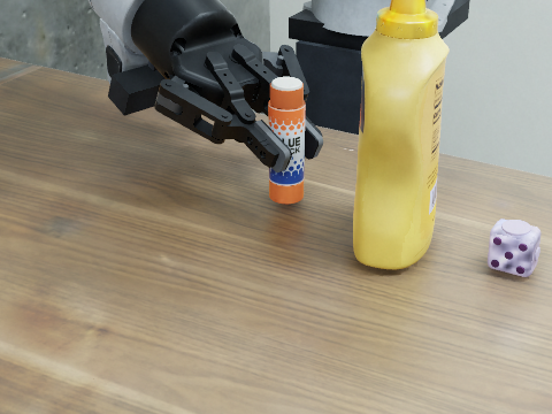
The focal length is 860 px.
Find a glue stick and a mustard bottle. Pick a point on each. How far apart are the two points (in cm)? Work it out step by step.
Glue stick: at (284, 192), depth ≈ 66.1 cm
Mustard bottle: at (414, 114), depth ≈ 54.7 cm
Gap in the image plane ≈ 10.4 cm
Depth gap = 66.1 − 54.7 = 11.4 cm
Distance = √(gap in the image plane² + depth gap²) = √(10.4² + 11.4²) = 15.4 cm
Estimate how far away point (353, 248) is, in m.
0.628
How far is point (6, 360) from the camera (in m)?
0.504
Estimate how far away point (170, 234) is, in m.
0.638
